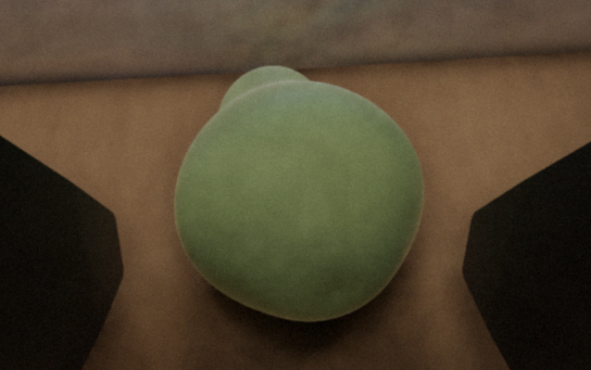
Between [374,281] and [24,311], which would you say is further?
[374,281]

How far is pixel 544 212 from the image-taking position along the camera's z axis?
66 mm

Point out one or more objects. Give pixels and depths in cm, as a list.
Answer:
- green pear [311,170]: 7.7 cm

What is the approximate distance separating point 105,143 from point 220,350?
0.174 feet

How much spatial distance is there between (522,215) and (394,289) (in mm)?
43

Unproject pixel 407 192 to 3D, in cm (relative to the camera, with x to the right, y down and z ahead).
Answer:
(1.6, 0.1, 8.5)

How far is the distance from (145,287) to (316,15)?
6.5cm

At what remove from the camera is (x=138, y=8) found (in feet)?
0.38

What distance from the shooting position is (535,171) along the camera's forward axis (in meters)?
0.12

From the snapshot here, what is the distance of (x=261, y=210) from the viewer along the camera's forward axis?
0.253ft

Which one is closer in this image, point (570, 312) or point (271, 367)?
point (570, 312)

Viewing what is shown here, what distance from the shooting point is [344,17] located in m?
0.12

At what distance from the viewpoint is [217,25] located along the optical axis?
0.12 meters

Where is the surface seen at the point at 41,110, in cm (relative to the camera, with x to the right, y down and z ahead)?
(-5.8, -1.7, 12.9)

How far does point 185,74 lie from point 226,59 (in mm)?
11

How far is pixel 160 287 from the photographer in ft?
0.36

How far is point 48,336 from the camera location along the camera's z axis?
0.06m

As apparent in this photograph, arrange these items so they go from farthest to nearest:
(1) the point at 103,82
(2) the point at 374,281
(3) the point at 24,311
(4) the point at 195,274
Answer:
(1) the point at 103,82, (4) the point at 195,274, (2) the point at 374,281, (3) the point at 24,311
